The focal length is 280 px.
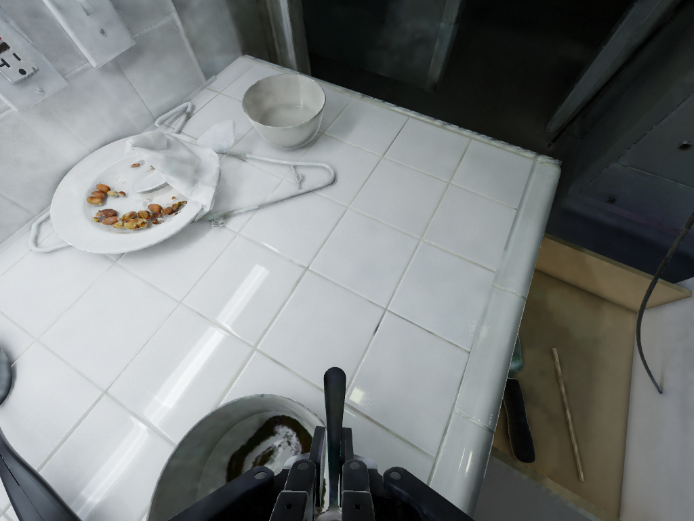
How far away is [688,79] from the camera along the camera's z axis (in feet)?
3.42

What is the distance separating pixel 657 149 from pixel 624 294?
1.16 metres

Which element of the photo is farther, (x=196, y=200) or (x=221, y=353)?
(x=196, y=200)

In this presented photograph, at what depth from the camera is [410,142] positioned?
457mm

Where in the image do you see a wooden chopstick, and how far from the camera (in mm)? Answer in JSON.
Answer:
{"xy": [573, 439], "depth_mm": 419}

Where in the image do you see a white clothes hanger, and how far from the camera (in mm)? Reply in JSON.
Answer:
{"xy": [290, 163], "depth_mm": 428}

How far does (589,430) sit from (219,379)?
54.4 centimetres

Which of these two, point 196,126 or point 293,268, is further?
point 196,126

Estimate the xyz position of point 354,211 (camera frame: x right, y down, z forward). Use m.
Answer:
(0.010, -0.070, 0.395)

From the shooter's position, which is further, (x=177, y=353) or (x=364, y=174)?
(x=364, y=174)

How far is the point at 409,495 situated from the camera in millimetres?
115

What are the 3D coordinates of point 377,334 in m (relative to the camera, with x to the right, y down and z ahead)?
(0.035, 0.085, 0.319)

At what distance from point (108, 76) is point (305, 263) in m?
0.38

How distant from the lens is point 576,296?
0.52 m

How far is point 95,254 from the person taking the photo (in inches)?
14.28

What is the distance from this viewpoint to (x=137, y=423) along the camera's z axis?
0.28m

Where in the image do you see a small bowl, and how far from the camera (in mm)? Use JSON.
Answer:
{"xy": [273, 108], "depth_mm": 468}

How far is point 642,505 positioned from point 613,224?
1.63 metres

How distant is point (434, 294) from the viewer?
0.34 meters

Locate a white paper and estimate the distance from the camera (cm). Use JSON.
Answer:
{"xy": [198, 164], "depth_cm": 36.9}

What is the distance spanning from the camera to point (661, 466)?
0.36 meters
